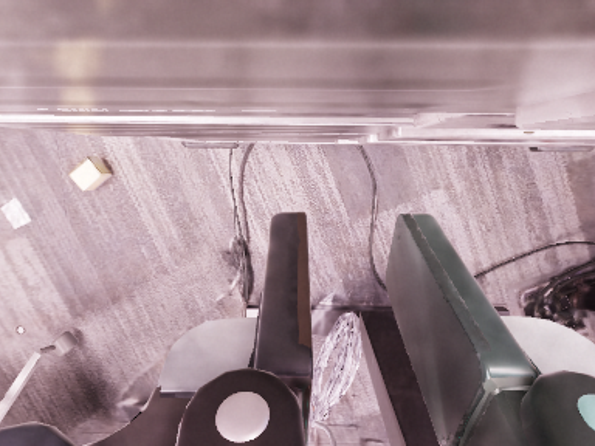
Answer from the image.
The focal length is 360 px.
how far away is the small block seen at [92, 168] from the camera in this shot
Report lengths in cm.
79.7 centimeters
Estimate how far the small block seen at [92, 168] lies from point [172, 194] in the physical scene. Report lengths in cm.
17.9 centimeters
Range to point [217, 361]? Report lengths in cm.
4.6 centimeters
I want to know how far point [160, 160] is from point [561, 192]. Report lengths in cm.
93.6 centimeters
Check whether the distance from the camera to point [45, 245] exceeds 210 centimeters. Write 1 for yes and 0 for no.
0
